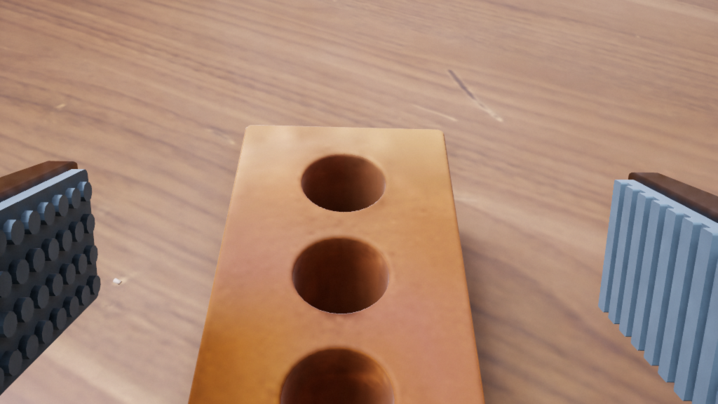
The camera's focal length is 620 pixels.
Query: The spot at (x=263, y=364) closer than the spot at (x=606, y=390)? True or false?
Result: True
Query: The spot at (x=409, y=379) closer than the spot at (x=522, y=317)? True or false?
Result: True
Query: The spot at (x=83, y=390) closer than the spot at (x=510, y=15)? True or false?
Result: True
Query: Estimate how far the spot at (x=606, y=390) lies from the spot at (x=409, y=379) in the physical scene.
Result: I get 2.8 inches.
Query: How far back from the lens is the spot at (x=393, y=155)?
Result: Approximately 6.3 inches.
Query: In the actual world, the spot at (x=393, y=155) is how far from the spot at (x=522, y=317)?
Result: That's roughly 2.3 inches.
